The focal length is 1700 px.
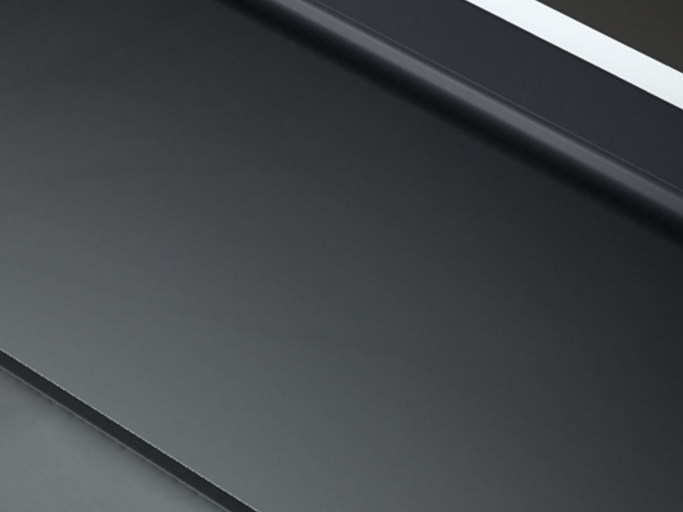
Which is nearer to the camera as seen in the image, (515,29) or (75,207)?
(75,207)

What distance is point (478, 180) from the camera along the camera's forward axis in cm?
26.2

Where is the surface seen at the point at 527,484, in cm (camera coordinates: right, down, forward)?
(3.7, 4.6, 33.9)

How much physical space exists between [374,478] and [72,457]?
0.424ft

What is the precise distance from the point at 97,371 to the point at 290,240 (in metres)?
0.143

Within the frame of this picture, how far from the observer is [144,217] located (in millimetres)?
349

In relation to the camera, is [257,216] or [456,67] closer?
[257,216]

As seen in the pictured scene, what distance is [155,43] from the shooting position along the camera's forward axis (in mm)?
290

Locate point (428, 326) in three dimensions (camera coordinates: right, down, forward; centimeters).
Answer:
(1.6, 1.3, 31.1)

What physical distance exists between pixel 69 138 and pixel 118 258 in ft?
0.139

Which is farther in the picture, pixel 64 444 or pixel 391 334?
pixel 64 444

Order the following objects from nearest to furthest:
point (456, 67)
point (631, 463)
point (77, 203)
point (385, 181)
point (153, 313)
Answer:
point (385, 181), point (631, 463), point (77, 203), point (153, 313), point (456, 67)

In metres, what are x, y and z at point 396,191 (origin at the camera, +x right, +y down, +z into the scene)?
(0.009, -0.011, 0.280)

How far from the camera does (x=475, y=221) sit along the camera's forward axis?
0.272m

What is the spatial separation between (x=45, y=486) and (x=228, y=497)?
52mm

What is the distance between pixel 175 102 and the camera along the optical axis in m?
0.302

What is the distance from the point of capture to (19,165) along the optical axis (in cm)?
36.8

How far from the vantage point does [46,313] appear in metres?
0.434

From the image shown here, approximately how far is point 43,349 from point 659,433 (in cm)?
21.6

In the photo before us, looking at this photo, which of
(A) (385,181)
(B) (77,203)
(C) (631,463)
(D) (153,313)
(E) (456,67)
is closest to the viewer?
(A) (385,181)

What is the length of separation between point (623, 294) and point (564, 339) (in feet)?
0.079

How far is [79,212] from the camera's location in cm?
36.9

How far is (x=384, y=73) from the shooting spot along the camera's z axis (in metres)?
0.257
